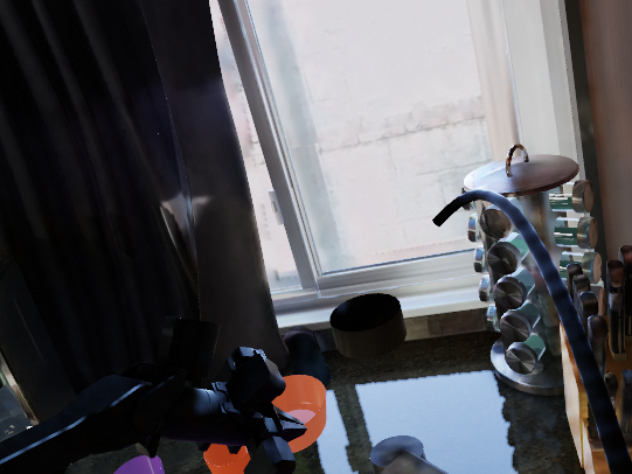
How far away from the viewer does point (139, 102) sit, in millimeters? Return JSON. -> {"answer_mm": 952}
Point (47, 173) — depth, in millimeters? Return JSON. -> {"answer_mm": 1060}
What's the range from the camera to point (172, 153), in millimeters? Return JSON. -> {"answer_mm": 1021}
